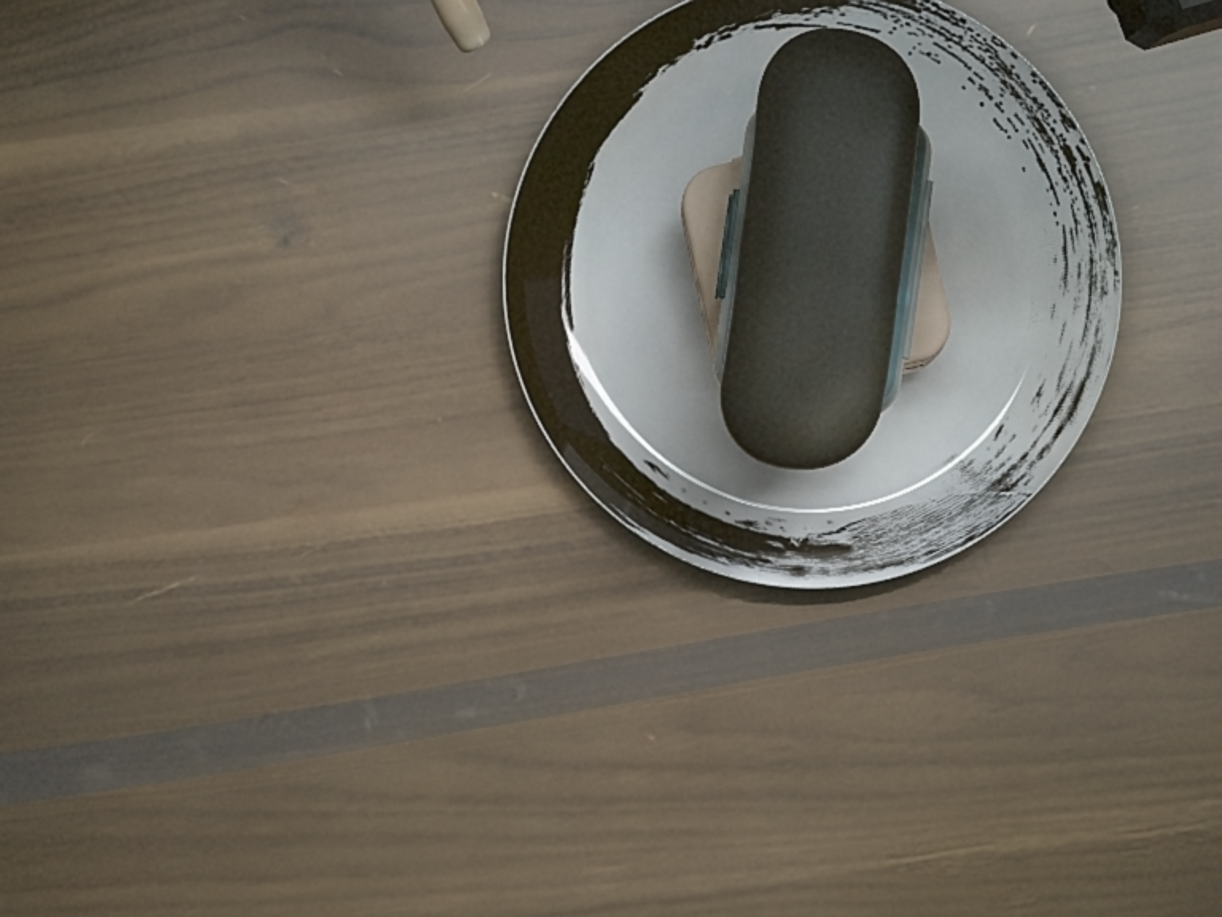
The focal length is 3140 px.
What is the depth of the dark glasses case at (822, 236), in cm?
120.5
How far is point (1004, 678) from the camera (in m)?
1.314
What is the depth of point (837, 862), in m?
1.310
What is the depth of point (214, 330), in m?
1.333
